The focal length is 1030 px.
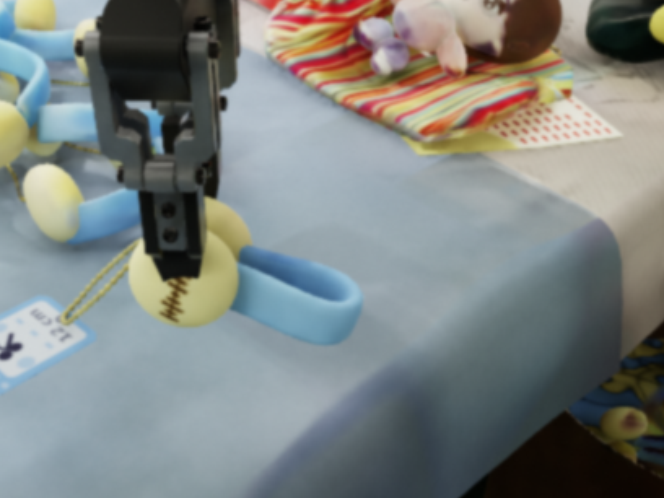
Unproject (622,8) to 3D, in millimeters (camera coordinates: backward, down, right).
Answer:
(-840, -195, 236)

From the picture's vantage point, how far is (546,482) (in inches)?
37.81

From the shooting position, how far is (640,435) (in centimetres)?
98.1

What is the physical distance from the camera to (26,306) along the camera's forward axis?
1.396ft

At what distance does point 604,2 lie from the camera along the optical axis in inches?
33.57

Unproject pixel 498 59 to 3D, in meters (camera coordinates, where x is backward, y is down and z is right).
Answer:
(-0.770, -0.142, 0.124)

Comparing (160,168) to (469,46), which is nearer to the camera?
(160,168)

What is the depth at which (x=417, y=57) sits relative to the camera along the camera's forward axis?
2.604 feet

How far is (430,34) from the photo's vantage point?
734 mm

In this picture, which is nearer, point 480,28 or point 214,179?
point 214,179

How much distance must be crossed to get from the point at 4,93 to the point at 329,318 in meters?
0.366

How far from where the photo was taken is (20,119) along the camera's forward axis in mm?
578

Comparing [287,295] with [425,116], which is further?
[425,116]

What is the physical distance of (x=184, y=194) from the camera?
0.344 m

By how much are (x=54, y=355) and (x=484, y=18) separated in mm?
465

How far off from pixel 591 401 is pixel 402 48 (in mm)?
480

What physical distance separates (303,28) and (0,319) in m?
0.428
